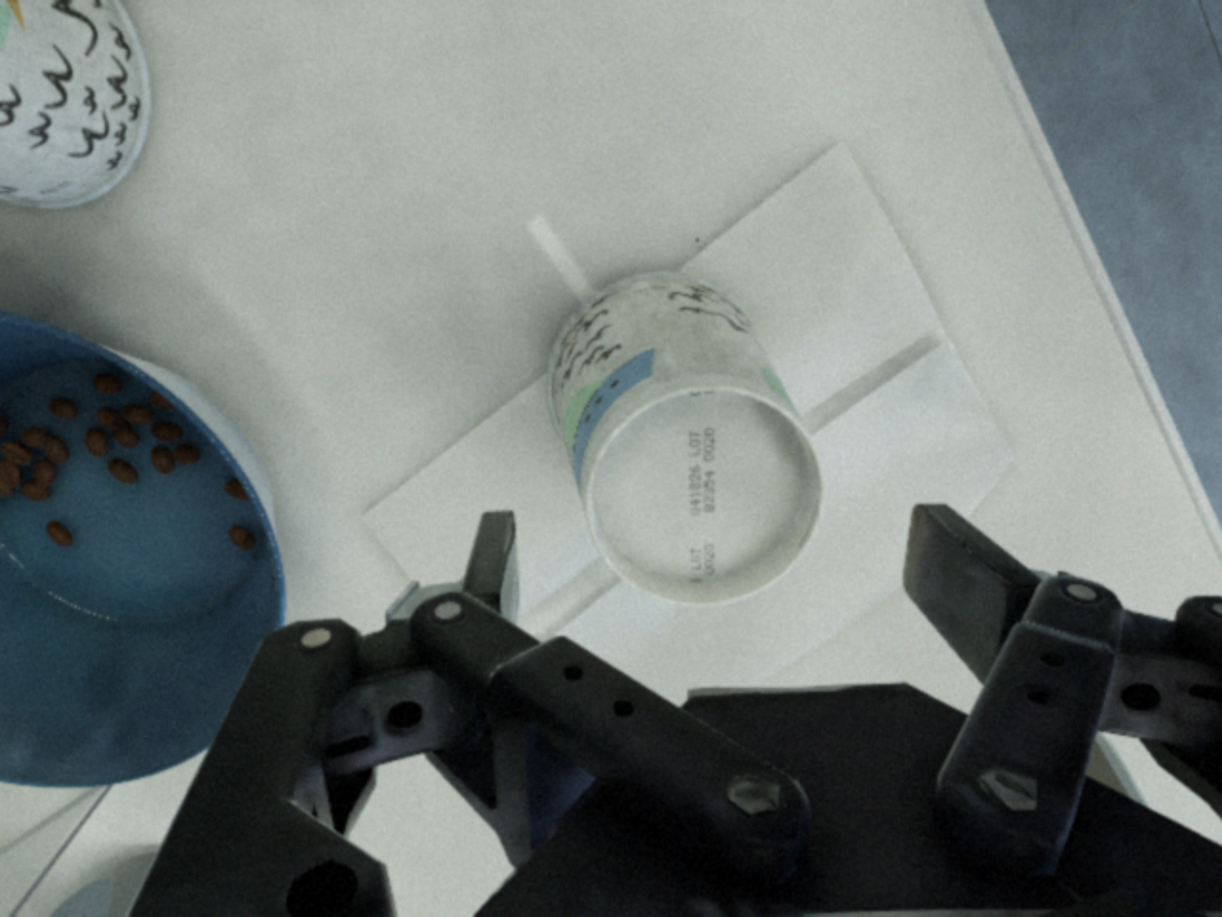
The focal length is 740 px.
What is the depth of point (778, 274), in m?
0.27
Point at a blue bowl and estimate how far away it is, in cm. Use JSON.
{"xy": [140, 690], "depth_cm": 29.3}
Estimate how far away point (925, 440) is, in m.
0.30
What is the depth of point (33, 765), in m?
0.27
